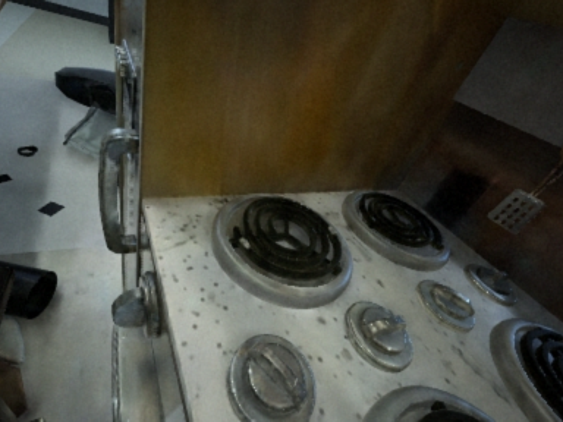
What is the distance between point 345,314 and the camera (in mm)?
220

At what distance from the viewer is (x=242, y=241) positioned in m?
0.220

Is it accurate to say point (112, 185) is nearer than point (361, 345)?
No

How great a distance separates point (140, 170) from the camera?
22.8cm

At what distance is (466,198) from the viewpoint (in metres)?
0.382

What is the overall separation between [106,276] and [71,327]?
0.520 ft

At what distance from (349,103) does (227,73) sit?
13.7 cm

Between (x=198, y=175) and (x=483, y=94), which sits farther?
(x=483, y=94)

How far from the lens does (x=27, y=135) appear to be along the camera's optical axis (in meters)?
1.116

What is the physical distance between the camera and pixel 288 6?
20.2cm

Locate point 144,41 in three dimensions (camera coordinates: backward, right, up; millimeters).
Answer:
(-173, -89, 110)

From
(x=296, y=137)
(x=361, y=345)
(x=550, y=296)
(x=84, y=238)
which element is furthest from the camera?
(x=84, y=238)

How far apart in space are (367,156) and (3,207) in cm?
108.5

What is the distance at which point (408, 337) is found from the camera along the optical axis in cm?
21.7

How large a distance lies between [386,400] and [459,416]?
4.2 cm

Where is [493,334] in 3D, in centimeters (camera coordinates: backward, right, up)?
(-25.4, 18.4, -10.9)

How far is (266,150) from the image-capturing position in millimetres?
278
